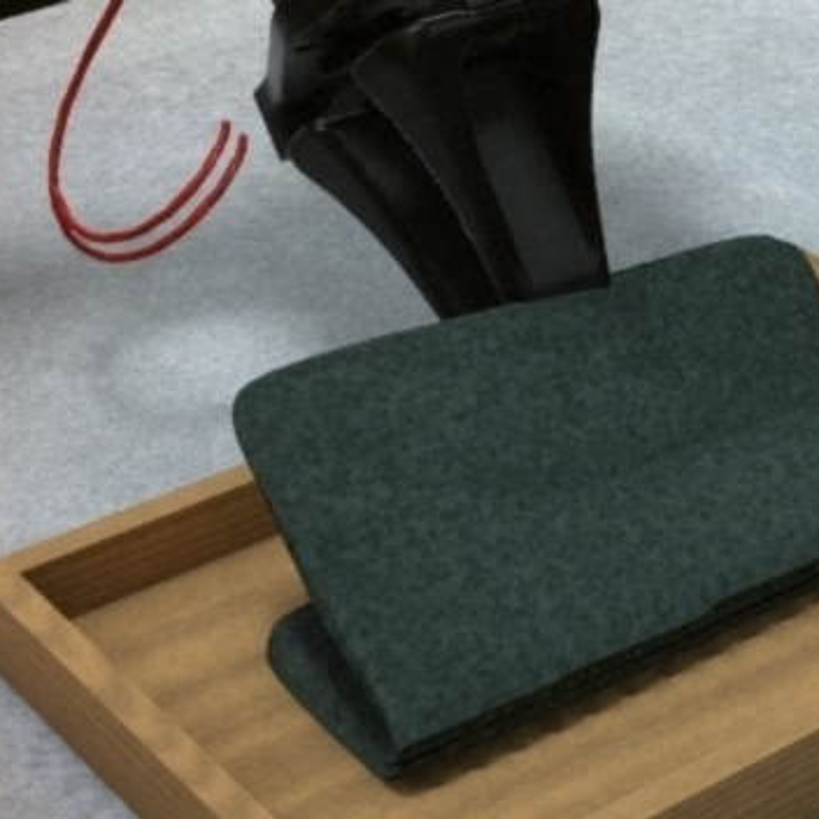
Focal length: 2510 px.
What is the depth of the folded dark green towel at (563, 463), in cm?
54.8
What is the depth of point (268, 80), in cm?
60.9
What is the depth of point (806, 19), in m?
0.872
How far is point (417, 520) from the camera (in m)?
0.517
